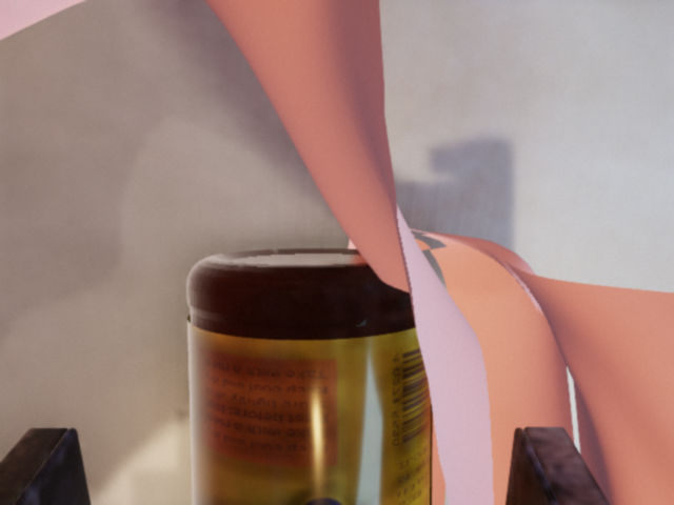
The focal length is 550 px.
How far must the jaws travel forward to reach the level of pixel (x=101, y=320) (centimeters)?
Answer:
3.9 cm
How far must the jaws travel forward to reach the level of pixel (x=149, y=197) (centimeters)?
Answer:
4.9 cm
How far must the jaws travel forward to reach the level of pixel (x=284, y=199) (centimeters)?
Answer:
5.5 cm
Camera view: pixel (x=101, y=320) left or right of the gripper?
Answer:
Left
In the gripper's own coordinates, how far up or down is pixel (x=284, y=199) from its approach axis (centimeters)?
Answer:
Up 3.0 cm
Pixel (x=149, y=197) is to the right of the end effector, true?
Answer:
No
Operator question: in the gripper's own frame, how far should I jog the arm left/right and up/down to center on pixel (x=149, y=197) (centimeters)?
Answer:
Left 3.7 cm, up 3.2 cm
